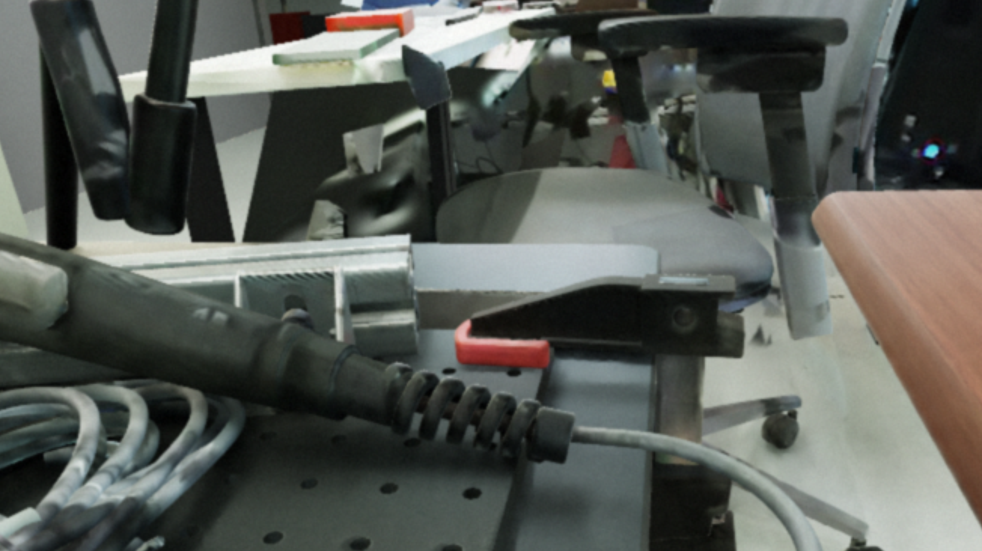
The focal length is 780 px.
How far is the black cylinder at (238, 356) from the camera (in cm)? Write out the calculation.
Physical size ≈ 2.7 cm
Edges: (228, 397), (250, 310)
Size in pixels = sqrt((250 - 228)^2 + (397 - 310)^2) = 90 px
Distance from the camera = focal length * physical size / size in pixels = 780 * 2.7 / 90 = 23.4 cm
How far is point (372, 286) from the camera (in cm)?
29.7
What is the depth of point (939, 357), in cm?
24.5
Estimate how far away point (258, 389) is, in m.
0.231
